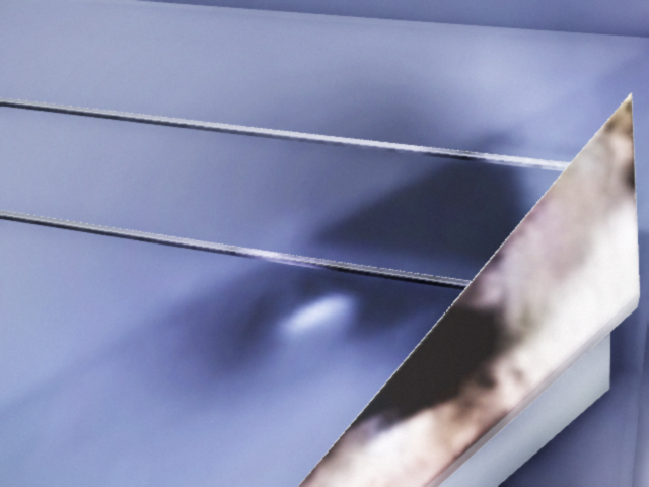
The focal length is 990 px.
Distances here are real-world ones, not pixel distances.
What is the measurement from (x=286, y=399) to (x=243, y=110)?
120 millimetres

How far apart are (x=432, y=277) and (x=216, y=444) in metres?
0.080

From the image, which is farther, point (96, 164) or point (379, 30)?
point (379, 30)

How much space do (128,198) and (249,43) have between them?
0.272ft

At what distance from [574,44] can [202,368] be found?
0.177 meters

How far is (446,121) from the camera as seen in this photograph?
340mm

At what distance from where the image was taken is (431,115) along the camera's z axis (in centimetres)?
34.3

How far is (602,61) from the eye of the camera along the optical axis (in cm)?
34.7

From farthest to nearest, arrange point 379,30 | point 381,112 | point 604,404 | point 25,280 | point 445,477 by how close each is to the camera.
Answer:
point 379,30 → point 381,112 → point 25,280 → point 604,404 → point 445,477

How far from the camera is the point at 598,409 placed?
26.8cm

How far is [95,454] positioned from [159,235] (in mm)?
76

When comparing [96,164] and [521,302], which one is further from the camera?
[96,164]

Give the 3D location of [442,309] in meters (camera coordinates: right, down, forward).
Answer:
(0.035, 0.020, 0.294)

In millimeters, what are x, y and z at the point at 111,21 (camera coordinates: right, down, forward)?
(-85, -89, 398)

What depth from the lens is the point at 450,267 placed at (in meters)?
0.303

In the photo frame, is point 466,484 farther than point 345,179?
No

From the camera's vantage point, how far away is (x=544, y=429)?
256 millimetres

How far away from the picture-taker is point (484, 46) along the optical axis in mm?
360

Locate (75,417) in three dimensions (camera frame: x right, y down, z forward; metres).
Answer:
(-0.072, 0.050, 0.287)

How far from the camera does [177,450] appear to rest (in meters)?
0.277

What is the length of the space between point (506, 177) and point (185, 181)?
0.354 ft

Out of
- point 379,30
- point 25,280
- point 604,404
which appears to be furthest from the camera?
point 379,30

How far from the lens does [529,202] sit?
31.4cm
